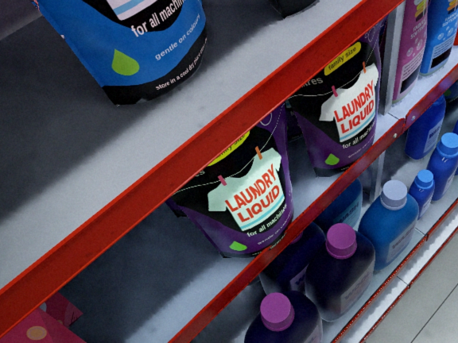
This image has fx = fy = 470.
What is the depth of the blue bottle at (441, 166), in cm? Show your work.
True size ≈ 6.6 cm
Opposite edges: (428, 161), (455, 171)
Apparent size = √((455 - 428)² + (171 - 161)²) = 29 px
Depth = focal length × true size / apparent size = 470 × 6.6 / 29 = 107.0 cm
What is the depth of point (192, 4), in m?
0.462
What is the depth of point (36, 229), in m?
0.411
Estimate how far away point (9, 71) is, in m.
0.533
